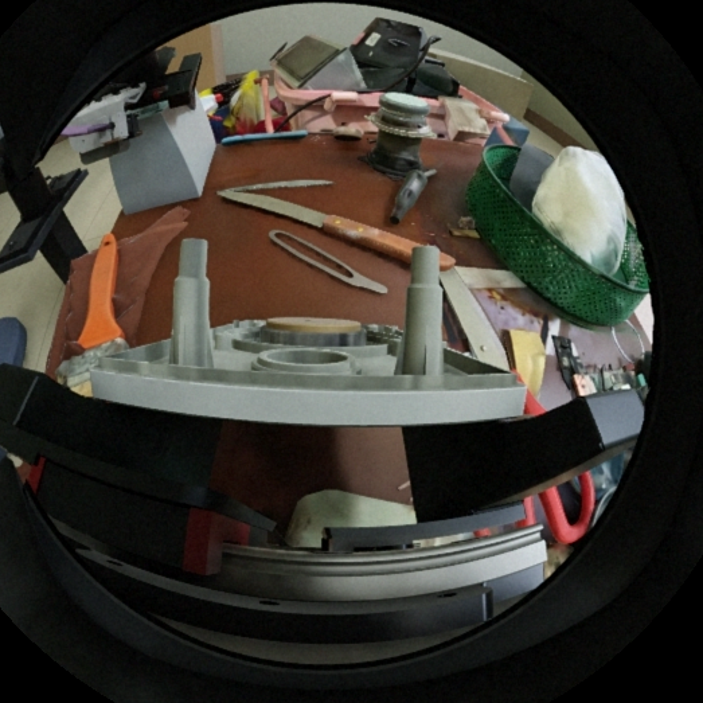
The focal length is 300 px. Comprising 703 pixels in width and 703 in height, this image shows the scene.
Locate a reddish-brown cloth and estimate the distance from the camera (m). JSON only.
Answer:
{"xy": [129, 270], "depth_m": 0.213}

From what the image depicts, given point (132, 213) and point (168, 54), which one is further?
point (132, 213)

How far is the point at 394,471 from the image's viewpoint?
6.67 inches

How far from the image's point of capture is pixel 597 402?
3.9 centimetres

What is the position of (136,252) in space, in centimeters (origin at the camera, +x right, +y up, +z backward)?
(-20.4, 9.0, -22.3)

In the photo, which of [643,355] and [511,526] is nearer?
[511,526]

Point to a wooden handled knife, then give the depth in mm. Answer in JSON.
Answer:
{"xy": [371, 238], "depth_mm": 243}

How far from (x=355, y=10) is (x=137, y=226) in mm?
1760

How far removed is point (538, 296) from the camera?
25.2 centimetres

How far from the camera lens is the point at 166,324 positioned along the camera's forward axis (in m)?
0.20

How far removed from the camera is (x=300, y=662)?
0.01 m

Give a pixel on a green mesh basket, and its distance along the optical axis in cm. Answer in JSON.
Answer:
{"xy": [498, 163], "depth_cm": 33.1}

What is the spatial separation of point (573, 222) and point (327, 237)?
22.5 centimetres

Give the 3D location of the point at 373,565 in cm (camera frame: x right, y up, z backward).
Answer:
(0.3, -2.7, -3.1)

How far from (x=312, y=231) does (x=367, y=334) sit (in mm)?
137

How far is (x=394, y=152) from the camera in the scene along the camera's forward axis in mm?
302

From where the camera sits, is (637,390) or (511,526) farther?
(637,390)

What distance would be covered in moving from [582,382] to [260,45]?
6.169 ft

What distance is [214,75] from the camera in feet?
2.51

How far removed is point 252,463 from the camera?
6.38 inches
